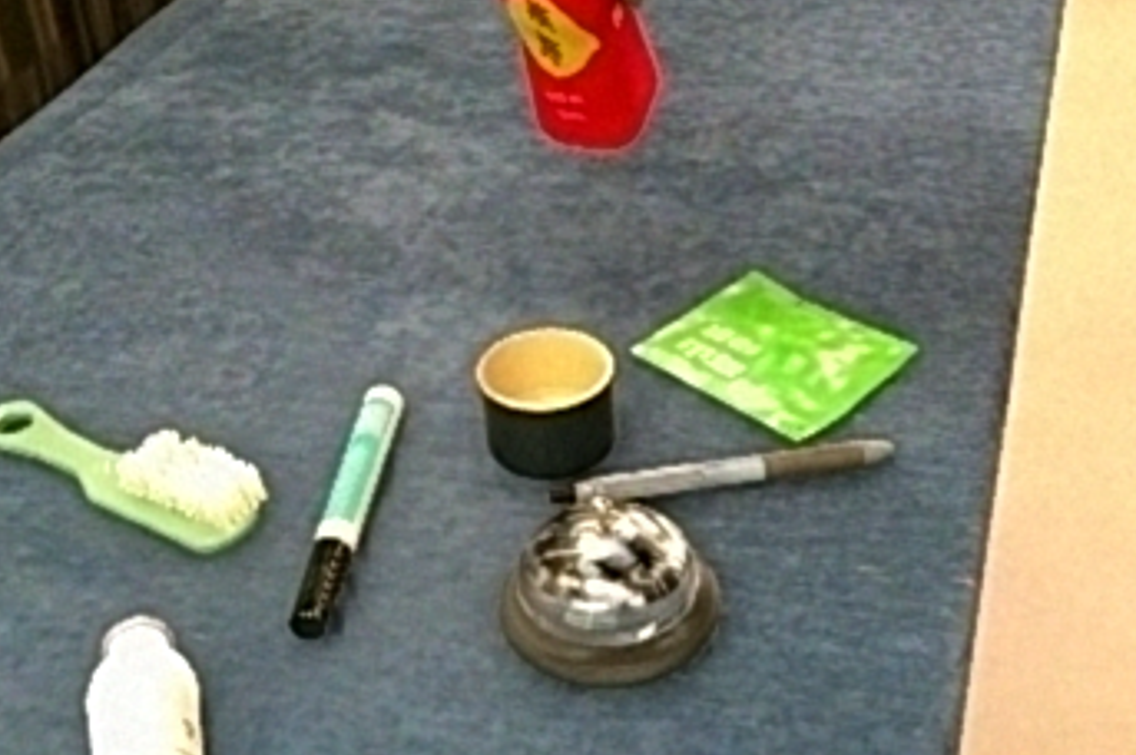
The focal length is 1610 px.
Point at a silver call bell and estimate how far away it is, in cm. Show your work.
Location: (634, 597)
Edge pixels: (537, 671), (678, 529)
Size in the image = sqrt((678 - 537)^2 + (671 - 529)^2) = 200 px
Actual size: about 7.3 cm
Distance = focal length * actual size / size in the image = 1610 * 7.3 / 200 = 58.8 cm
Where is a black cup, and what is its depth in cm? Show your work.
Location: (564, 408)
Edge pixels: (480, 405), (616, 405)
Size in the image = 616 - 480 = 136 px
Actual size: about 5.7 cm
Distance = focal length * actual size / size in the image = 1610 * 5.7 / 136 = 67.5 cm
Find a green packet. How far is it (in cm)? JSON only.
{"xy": [733, 336], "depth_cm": 74.8}
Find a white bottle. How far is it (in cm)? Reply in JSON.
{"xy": [144, 673], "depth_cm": 55.4}
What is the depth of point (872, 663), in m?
0.572
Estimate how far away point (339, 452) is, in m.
0.715
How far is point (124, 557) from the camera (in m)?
0.667
